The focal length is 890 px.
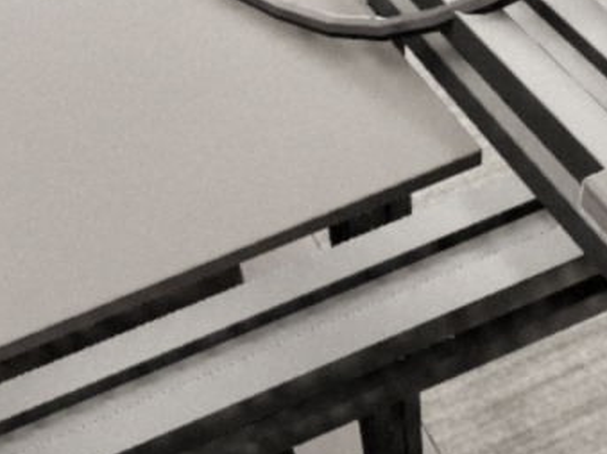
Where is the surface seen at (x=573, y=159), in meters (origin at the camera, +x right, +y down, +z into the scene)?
(0.057, -0.014, 0.194)

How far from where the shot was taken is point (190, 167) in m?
0.23

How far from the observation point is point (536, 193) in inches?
8.58

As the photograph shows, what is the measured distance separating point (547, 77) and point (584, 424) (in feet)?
2.54

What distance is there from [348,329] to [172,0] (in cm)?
13.3

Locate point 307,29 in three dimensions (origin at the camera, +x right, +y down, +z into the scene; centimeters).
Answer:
(0.1, -5.8, 26.2)

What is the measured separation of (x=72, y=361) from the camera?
0.671 feet

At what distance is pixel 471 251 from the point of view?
21.8 centimetres

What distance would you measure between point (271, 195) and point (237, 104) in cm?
3.6

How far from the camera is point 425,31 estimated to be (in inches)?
9.03

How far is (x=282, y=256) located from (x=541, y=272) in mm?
568

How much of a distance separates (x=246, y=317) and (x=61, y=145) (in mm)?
78

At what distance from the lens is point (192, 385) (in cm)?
19.7

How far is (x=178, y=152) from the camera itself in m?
0.24

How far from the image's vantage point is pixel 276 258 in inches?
30.24

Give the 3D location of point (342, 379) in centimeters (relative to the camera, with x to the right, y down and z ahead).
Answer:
(0.9, 3.5, 20.3)

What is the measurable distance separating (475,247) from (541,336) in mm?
30

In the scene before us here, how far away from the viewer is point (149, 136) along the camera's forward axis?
0.791 feet
